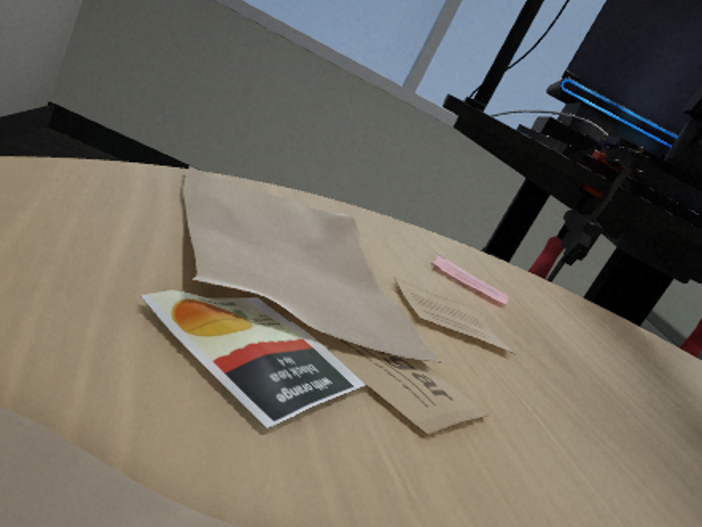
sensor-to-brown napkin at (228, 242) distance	278 millimetres
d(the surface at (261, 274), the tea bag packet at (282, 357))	63 millimetres
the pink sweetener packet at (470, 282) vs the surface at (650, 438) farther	the pink sweetener packet at (470, 282)
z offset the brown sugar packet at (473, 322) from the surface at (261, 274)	90 millimetres
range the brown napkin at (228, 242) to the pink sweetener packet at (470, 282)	203 millimetres
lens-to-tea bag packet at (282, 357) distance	201 millimetres
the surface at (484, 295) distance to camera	425 millimetres
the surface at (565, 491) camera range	225 millimetres
